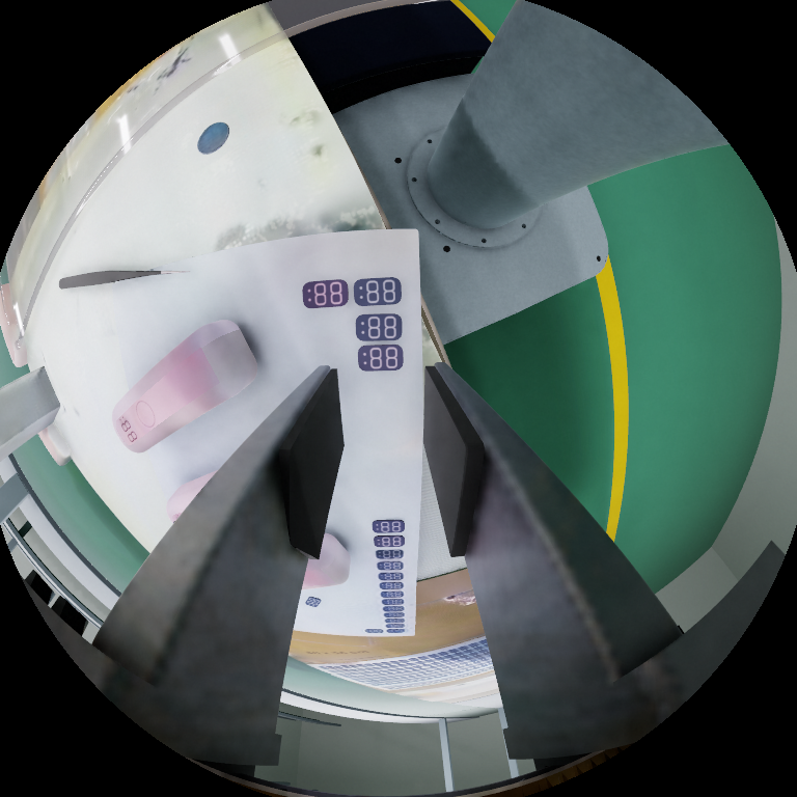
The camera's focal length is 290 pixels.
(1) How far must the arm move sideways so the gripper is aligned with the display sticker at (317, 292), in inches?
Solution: left by 1.0
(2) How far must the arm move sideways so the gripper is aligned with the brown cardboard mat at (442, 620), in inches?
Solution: right by 1.9
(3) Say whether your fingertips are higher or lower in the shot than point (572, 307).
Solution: lower
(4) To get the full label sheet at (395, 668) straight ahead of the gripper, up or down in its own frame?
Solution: down
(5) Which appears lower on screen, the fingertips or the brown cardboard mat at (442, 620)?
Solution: the brown cardboard mat at (442, 620)
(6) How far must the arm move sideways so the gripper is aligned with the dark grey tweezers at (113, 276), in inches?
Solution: left by 5.3
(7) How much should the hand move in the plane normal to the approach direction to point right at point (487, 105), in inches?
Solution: right by 3.3 and up by 8.3
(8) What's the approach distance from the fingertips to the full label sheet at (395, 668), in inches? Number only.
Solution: 1.4
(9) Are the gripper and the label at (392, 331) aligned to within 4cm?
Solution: yes
